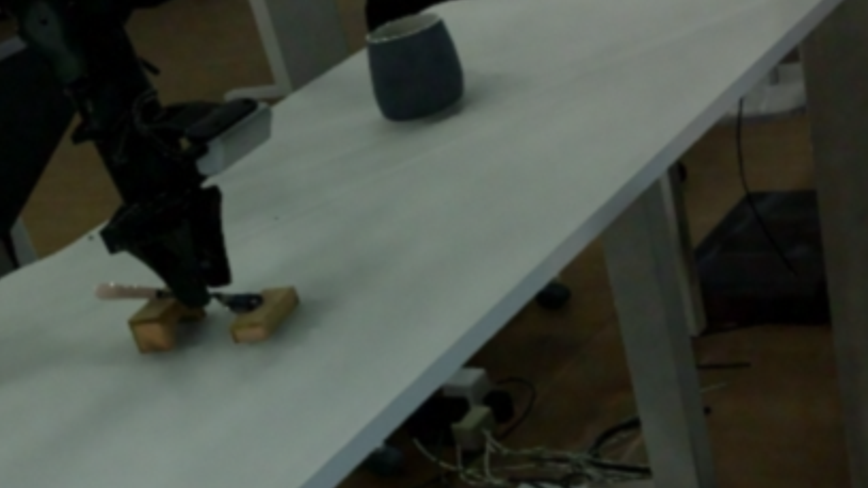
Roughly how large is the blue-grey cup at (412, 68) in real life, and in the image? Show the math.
Real span: about 9.1 cm
Opposite edges: (371, 82), (458, 53)
Span in pixels = sqrt((458 - 371)^2 + (82 - 53)^2) = 92 px
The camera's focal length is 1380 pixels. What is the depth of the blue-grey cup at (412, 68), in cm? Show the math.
Depth = focal length * real span / span in pixels = 1380 * 9.1 / 92 = 136.5 cm
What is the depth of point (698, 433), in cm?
182.7
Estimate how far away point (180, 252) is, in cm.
101.4
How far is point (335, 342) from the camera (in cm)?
98.9
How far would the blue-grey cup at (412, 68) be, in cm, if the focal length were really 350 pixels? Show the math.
Depth = focal length * real span / span in pixels = 350 * 9.1 / 92 = 34.6 cm
